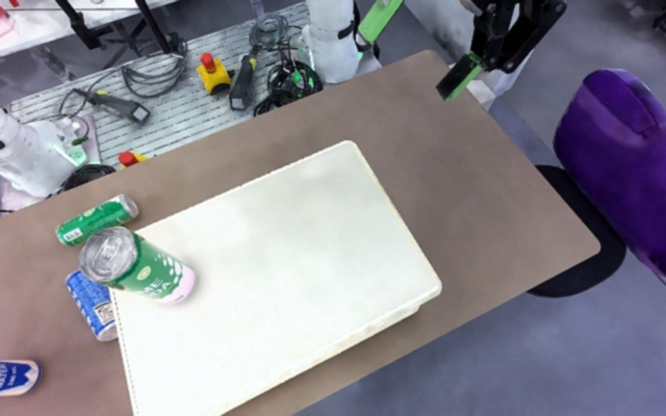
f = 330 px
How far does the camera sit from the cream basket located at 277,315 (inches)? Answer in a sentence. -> The camera sees the cream basket located at 277,315 at a depth of 15.5 in.
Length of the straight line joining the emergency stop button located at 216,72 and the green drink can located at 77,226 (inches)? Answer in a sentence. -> Measured point to point, the emergency stop button located at 216,72 and the green drink can located at 77,226 are 21.4 in apart.
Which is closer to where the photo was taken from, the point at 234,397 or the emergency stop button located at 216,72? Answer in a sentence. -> For the point at 234,397 versus the emergency stop button located at 216,72, closer to the camera is the point at 234,397.
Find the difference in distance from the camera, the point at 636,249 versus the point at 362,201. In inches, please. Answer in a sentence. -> Seen from the camera, the point at 636,249 lies further off than the point at 362,201 by about 21.9 in.
